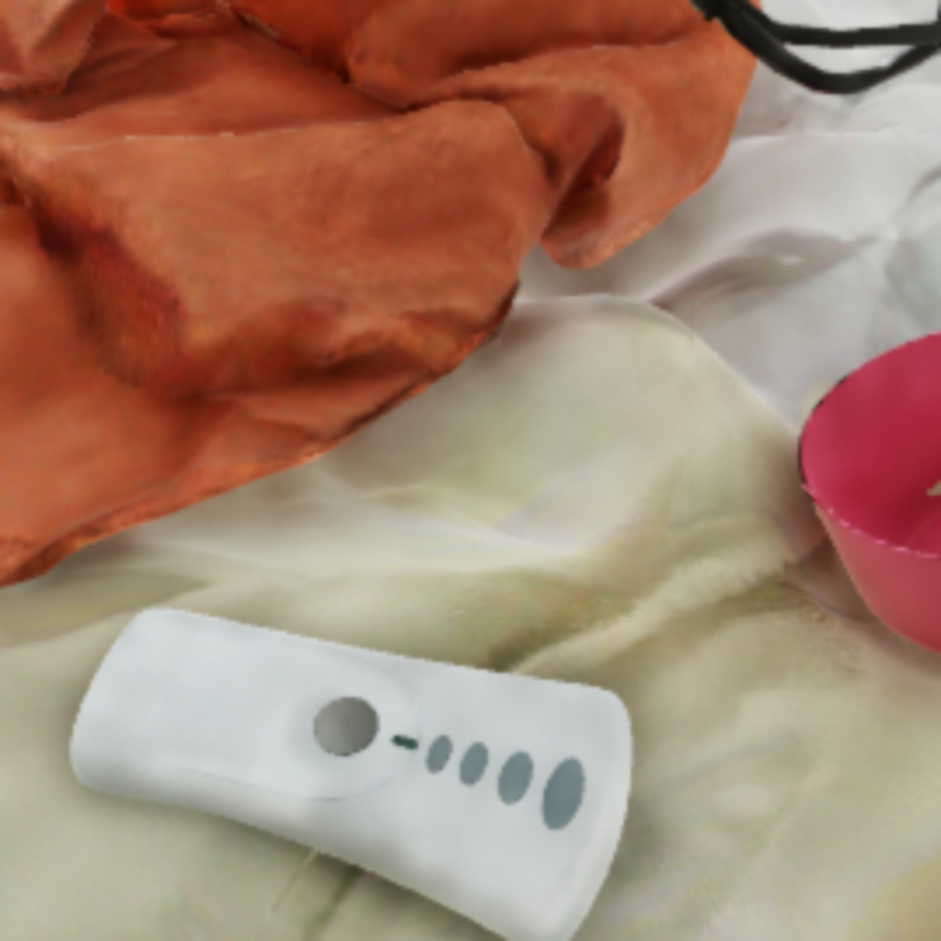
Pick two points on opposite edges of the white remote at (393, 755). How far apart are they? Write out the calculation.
Actual size ≈ 13.2 cm
Endpoints: (111, 650), (617, 839)
Apparent size = √((617 − 111)² + (839 − 650)²) = 540 px
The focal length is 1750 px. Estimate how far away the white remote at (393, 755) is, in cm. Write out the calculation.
Distance from the camera = focal length × actual size ÷ apparent size = 1750 × 13.2 ÷ 540 = 42.8 cm
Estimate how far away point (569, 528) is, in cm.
50.5
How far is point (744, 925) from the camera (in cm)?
39.6
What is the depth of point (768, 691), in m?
0.455
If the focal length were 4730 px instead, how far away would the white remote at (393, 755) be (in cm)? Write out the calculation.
Distance from the camera = focal length × actual size ÷ apparent size = 4730 × 13.2 ÷ 540 = 115.6 cm
